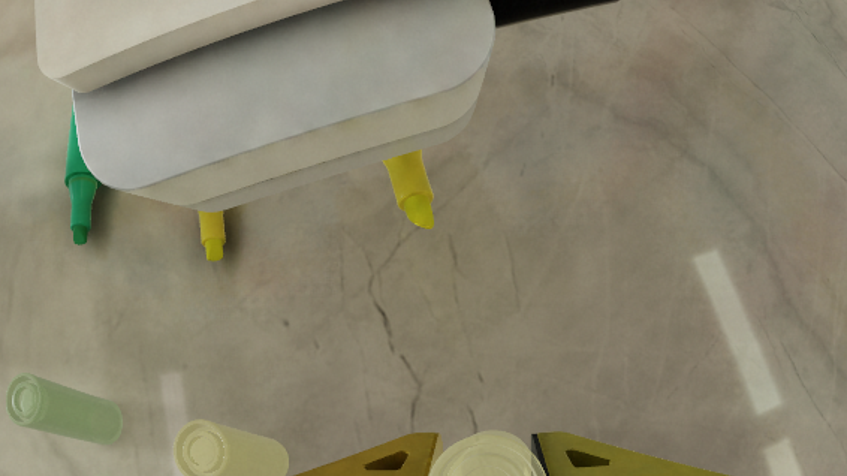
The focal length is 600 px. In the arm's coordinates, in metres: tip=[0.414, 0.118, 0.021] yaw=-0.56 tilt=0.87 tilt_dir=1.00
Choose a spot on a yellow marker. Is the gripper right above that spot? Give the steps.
Yellow marker: at (419, 210)
Going straight down, the gripper lands at: (492, 467)
Error right in the image ≈ -0.012 m
Error up in the image ≈ 0.050 m
Image right, in the arm's axes = (cos(yaw), sin(yaw)) = (cos(-0.56), sin(-0.56)) = (0.847, -0.531)
Image up, in the arm's axes = (-sin(yaw), cos(yaw)) = (0.531, 0.847)
Move = error right * image right + error up * image up = -0.012 * (0.847, -0.531) + 0.050 * (0.531, 0.847) = (0.016, 0.049) m
New position = tip + move = (0.414, 0.118) + (0.016, 0.049) = (0.430, 0.167) m
Distance to move = sqrt(0.016^2 + 0.049^2) = 0.052 m
Lined up (within 0.02 m)? 0.052 >= 0.02, so no
